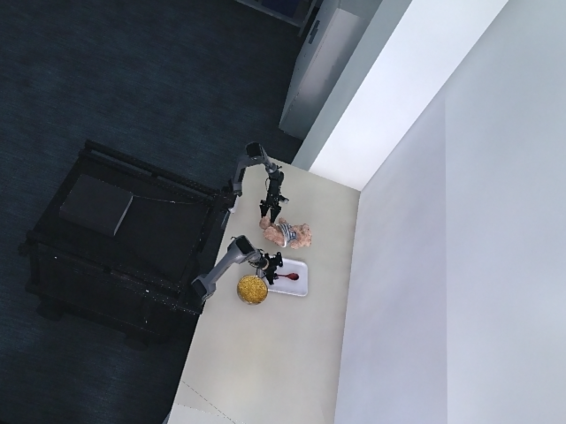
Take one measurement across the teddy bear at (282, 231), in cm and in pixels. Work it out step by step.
Physical size ≈ 28.1 cm
Endpoints: (259, 226), (311, 239)
Size in the image = √((311 − 259)² + (239 − 226)²) = 54 px
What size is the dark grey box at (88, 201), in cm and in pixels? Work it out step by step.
Physical size ≈ 26.7 cm
Endpoints: (69, 194), (124, 216)
Size in the image = √((124 − 69)² + (216 − 194)²) = 59 px
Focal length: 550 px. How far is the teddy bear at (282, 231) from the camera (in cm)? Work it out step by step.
Distance = focal length × physical size / size in the image = 550 × 28.1 / 54 = 286.2 cm
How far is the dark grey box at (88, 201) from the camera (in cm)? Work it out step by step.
Distance = focal length × physical size / size in the image = 550 × 26.7 / 59 = 248.9 cm
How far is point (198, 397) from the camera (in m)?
2.303
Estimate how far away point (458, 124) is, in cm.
225.6
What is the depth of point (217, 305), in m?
2.561
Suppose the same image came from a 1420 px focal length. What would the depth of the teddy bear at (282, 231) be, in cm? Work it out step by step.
Distance = focal length × physical size / size in the image = 1420 × 28.1 / 54 = 738.9 cm
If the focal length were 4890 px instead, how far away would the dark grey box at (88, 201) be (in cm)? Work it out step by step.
Distance = focal length × physical size / size in the image = 4890 × 26.7 / 59 = 2212.9 cm
